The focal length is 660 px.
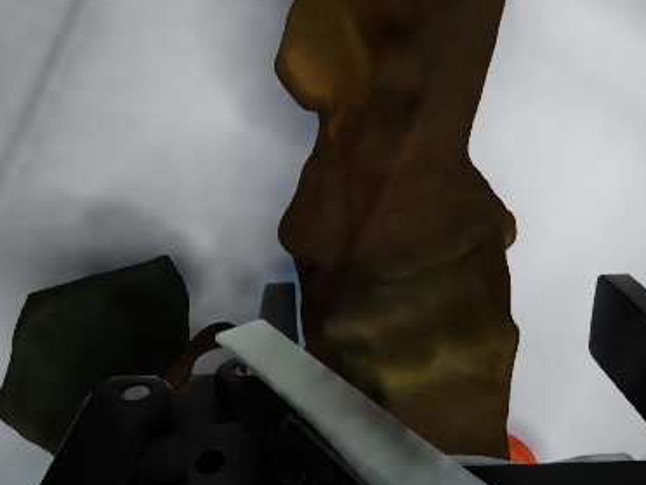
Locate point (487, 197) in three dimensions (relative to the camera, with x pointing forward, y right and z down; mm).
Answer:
(151, 37, -10)

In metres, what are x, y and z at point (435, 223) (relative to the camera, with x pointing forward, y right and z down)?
(0.146, 0.024, -0.004)

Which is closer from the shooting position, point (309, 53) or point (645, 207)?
point (309, 53)

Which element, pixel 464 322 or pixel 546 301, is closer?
pixel 464 322

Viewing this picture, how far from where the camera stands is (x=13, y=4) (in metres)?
0.124

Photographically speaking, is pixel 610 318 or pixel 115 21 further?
pixel 115 21

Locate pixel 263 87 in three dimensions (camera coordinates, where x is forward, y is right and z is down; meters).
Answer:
(0.188, -0.017, -0.044)

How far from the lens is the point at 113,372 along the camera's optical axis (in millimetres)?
186

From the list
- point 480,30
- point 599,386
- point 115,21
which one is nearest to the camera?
point 480,30

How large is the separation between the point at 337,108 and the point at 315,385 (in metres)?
0.078

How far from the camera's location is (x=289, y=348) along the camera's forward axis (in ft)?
0.354

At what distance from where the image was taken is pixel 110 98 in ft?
0.603

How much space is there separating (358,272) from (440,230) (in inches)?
0.80

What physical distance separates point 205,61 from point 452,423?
0.378 ft

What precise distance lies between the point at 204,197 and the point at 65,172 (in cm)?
4.0

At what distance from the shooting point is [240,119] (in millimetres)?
190

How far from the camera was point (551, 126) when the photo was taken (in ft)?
0.664

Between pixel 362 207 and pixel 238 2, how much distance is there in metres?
0.072

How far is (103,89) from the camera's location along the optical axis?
18.3cm

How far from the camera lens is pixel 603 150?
207 mm

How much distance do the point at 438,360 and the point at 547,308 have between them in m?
0.088

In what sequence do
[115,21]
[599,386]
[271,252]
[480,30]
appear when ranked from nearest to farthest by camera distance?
[480,30]
[115,21]
[271,252]
[599,386]

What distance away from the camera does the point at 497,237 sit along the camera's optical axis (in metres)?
0.160
